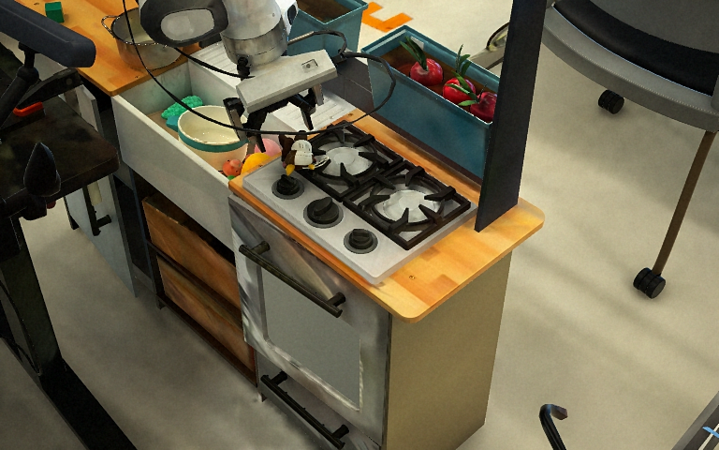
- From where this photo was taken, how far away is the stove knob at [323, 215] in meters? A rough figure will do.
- 1.4 m.
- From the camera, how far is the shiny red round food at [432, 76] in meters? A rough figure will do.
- 1.5 m.
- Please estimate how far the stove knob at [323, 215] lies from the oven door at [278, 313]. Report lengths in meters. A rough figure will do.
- 0.3 m.
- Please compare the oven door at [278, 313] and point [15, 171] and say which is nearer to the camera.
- Point [15, 171].
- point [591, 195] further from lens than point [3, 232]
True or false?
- True.
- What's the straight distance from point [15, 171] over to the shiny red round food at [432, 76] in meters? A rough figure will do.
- 0.6 m.
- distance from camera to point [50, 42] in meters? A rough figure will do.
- 1.0 m.
